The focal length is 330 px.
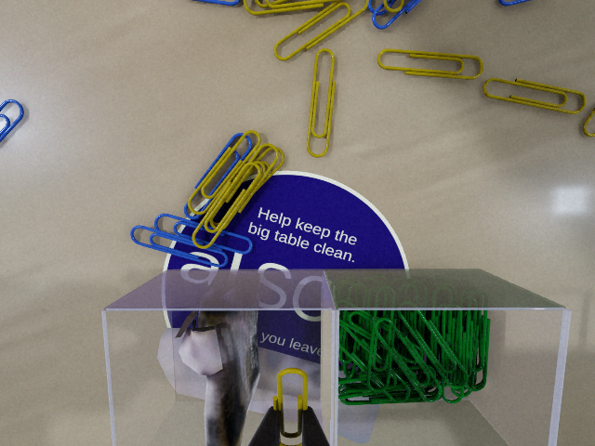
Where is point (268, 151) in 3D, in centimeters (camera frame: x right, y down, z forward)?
(-1.4, -3.5, 16.0)

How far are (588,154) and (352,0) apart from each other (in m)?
0.137

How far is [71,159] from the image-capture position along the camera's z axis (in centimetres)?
16.2

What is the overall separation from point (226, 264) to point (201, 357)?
0.056 metres

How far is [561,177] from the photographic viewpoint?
16.3cm

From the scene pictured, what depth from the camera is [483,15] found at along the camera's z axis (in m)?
0.154

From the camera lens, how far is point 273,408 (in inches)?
4.19

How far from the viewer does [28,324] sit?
0.173m

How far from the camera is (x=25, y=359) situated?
17.5 centimetres

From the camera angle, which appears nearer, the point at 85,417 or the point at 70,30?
the point at 70,30

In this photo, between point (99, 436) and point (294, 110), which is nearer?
point (294, 110)

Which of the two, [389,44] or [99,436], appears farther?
[99,436]

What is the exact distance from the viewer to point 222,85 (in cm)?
15.7

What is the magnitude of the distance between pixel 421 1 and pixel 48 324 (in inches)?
9.68

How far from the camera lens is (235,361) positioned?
0.439 ft

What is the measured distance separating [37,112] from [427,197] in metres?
0.195

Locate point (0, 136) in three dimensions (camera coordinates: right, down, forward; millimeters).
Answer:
(-143, -42, 159)
